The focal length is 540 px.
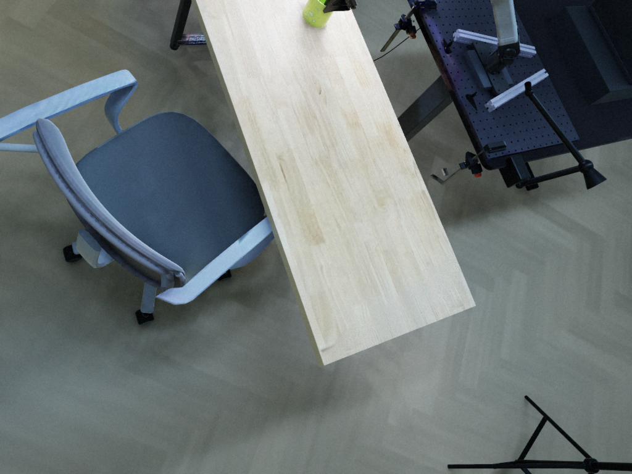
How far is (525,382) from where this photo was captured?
2423 mm

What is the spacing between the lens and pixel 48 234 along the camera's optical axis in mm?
1840

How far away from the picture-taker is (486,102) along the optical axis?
5.792ft

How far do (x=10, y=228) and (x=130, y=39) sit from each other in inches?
35.95

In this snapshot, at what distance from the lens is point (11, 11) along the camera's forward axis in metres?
2.05

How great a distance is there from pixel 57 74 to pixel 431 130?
169.0 cm

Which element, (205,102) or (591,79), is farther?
(205,102)

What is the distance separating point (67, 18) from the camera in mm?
2135

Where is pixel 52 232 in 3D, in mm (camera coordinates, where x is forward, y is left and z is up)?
(1847, 893, 14)

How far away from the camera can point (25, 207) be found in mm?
1839

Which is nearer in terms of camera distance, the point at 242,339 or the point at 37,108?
the point at 37,108

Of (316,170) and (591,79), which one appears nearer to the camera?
(316,170)

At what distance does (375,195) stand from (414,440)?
1093 mm

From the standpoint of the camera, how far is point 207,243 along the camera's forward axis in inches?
61.44

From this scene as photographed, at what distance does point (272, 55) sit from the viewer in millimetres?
1574

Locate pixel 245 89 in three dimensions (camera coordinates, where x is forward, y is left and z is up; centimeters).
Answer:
(149.7, 19.4, 40.5)

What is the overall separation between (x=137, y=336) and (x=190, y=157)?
2.140 ft
